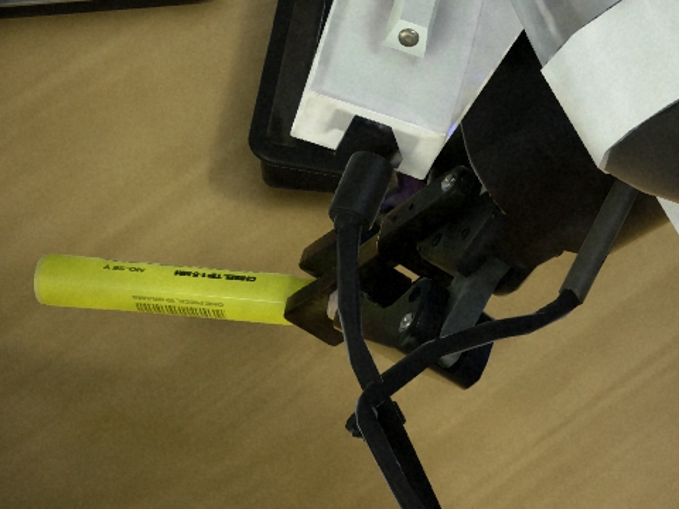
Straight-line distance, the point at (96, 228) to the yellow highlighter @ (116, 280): 9.3 cm.
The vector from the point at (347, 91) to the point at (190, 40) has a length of 37.3 cm.
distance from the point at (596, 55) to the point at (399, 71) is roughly 10.3 cm
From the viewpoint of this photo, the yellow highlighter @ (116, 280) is 81.2 cm away.
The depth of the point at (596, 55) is 50.5 cm.
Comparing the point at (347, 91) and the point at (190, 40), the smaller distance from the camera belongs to the point at (347, 91).
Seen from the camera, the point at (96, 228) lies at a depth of 90.2 cm.
